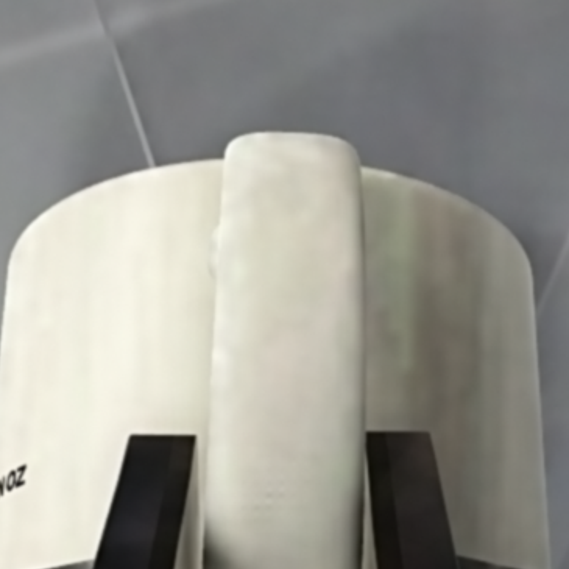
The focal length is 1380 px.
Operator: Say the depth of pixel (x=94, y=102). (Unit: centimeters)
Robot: 26.5cm
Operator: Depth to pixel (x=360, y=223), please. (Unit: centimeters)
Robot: 15.1cm
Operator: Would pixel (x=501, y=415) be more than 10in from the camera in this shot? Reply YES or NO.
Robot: NO
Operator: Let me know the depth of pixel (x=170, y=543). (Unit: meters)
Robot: 0.130m
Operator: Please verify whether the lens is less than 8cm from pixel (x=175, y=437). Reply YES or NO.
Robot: NO
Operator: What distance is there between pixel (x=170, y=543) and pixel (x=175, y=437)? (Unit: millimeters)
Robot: 24mm
